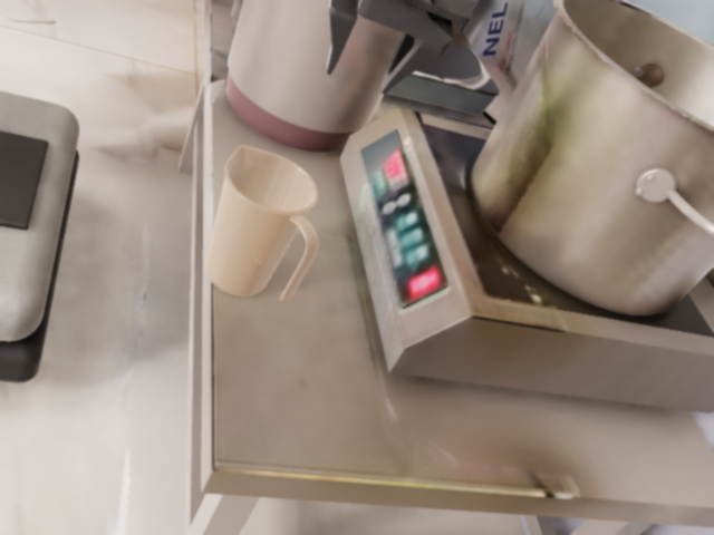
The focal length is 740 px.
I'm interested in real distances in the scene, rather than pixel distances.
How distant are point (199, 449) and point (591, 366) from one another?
481mm

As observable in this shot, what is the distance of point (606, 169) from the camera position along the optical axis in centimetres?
69.6

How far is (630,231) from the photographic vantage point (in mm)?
716

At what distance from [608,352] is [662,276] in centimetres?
9.4

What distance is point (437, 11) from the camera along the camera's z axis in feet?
1.711

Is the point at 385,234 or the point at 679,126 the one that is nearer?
the point at 679,126

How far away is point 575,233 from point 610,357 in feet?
0.462

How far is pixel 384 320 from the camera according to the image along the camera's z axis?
76.5 cm

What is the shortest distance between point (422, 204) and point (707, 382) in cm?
38.2

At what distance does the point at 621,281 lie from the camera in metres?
0.754

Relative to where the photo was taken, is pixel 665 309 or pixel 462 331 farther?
pixel 665 309

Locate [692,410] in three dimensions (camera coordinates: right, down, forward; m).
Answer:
(0.396, 0.169, 0.878)

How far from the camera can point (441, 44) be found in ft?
1.773

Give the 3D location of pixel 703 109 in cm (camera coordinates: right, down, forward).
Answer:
(41.9, -19.1, 89.9)

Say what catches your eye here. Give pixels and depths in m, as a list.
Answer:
- beige plastic measuring jug [267, 184]: 0.756 m
- induction cooker [413, 174]: 0.852 m

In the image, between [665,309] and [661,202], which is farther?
[665,309]

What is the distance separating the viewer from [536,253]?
77.1cm

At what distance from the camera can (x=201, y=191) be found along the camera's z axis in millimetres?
1286
